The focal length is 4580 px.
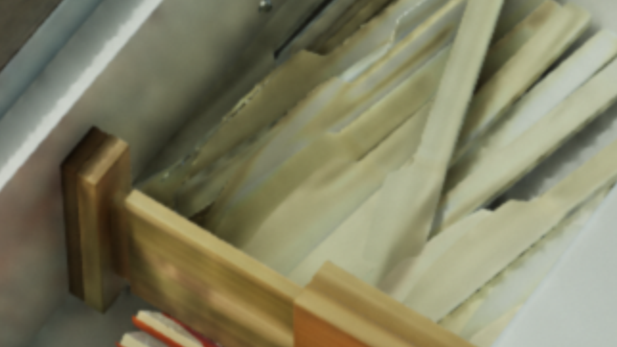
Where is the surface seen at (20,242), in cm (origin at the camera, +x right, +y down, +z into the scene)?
(-7.6, 1.8, 120.8)

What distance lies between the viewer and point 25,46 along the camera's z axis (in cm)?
118.0

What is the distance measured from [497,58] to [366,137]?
47mm

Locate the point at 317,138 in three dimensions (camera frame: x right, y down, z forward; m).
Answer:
(0.002, -0.010, 1.270)

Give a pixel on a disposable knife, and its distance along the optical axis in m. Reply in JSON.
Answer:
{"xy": [489, 140], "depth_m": 1.281}

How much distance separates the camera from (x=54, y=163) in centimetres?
120.1

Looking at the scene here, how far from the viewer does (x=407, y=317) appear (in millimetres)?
1179

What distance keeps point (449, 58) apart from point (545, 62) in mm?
30

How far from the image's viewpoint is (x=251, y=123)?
4.148 ft

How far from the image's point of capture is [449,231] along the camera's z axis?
1.258 m

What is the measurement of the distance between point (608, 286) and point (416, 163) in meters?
0.187

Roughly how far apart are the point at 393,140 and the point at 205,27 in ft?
0.214

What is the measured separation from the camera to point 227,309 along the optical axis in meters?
1.221

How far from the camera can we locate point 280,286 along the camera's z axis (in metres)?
1.196

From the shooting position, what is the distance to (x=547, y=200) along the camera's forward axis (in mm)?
1258
